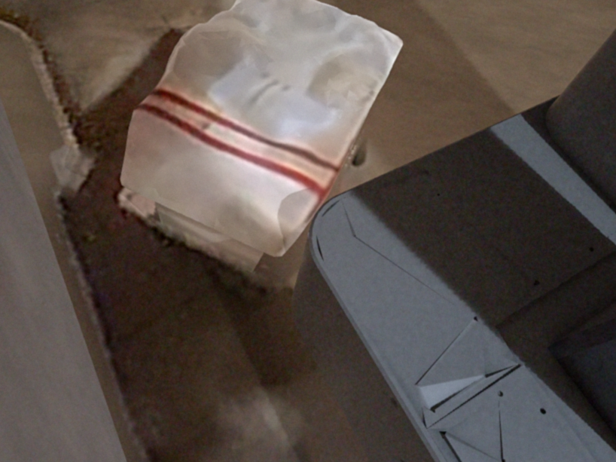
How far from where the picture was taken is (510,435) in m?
0.335

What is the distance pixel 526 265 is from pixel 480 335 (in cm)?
7.6

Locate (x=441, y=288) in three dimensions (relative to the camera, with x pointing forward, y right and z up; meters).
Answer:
(0.379, 0.106, -0.045)

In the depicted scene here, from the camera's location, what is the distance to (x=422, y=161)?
43.3 cm

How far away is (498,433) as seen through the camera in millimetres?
336

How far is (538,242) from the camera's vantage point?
1.339ft

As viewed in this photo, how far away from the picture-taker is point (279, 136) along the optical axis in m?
0.485

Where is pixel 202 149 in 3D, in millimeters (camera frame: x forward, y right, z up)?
(457, -106, 82)

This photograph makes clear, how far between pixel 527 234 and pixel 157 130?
359 millimetres

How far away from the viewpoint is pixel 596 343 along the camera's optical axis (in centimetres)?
32.5

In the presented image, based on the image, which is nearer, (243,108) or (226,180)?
(226,180)

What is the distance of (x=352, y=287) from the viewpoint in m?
0.371

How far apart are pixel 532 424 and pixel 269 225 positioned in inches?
9.98

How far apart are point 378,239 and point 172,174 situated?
7.66 inches

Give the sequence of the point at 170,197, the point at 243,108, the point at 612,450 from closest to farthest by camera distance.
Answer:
the point at 612,450 < the point at 170,197 < the point at 243,108

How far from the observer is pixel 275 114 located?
0.495 meters
